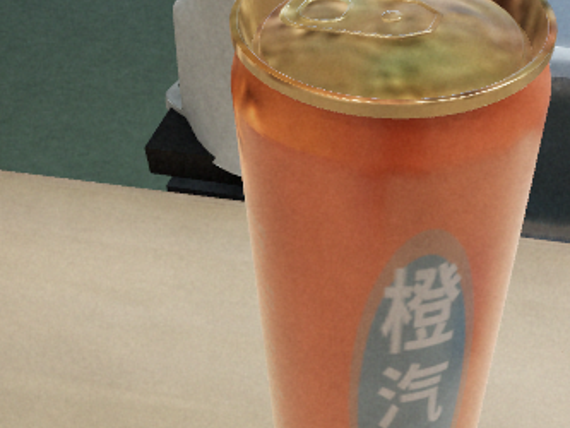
[request] Point (16,206) further away than the orange can @ (384,89)? Write 1 for yes and 0 for no.
[reply] 1
[request] Please tell me the depth of point (569,319) as seen from the camera. Tell me briefly.
[reply] 0.396 m.
[request] Which is further off, point (560,67) or point (418,285)? Answer in a sentence.
[reply] Point (560,67) is more distant.
[request] I'm wondering how far point (418,285) is from the orange can @ (384,89). Answer in a sentence.
[reply] It comes to 0.036 m.
[request] Which is nearer to us in this shot, point (379,339) or point (560,144)? Answer in a sentence.
[reply] It looks like point (379,339) is nearer.
